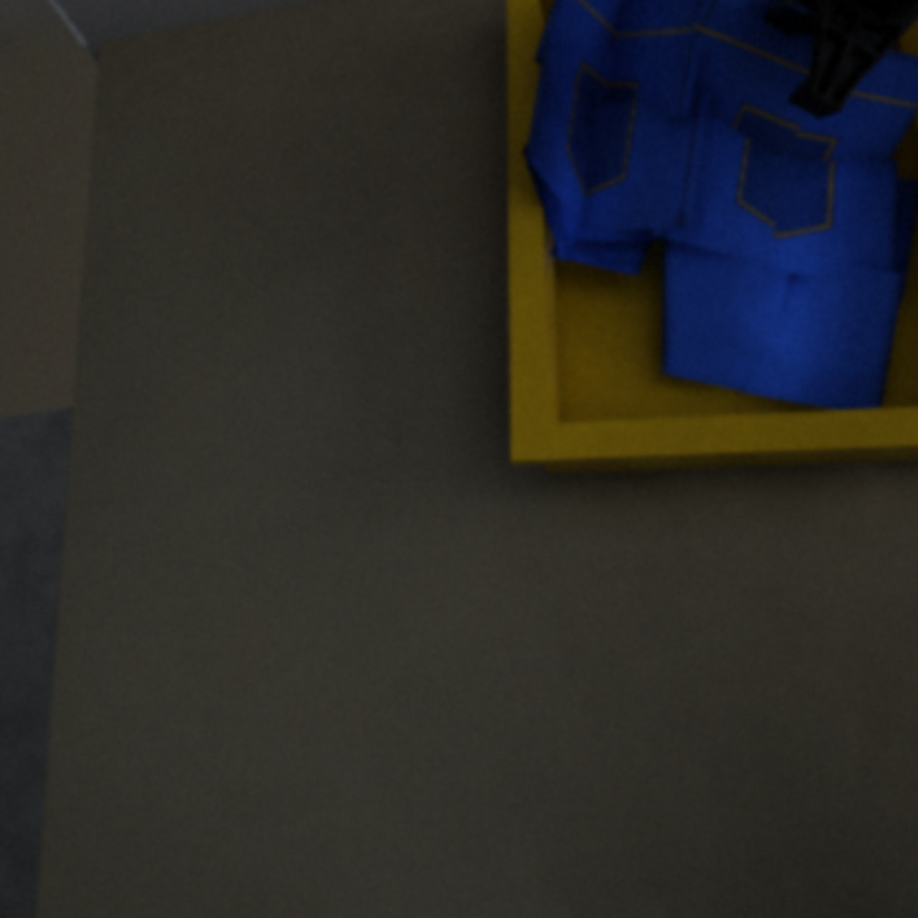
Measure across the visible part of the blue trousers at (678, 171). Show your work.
Physical size ≈ 26.1 cm
Endpoints: (528, 139), (915, 222)
Apparent size = √((915 - 528)² + (222 - 139)²) = 396 px
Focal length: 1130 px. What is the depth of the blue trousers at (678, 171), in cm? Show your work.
Distance from the camera = focal length × physical size / apparent size = 1130 × 26.1 / 396 = 74.5 cm
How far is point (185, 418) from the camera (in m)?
0.78
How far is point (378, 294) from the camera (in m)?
0.79
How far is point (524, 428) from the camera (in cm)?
65.3
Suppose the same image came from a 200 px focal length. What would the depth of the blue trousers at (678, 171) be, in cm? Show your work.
Distance from the camera = focal length × physical size / apparent size = 200 × 26.1 / 396 = 13.2 cm
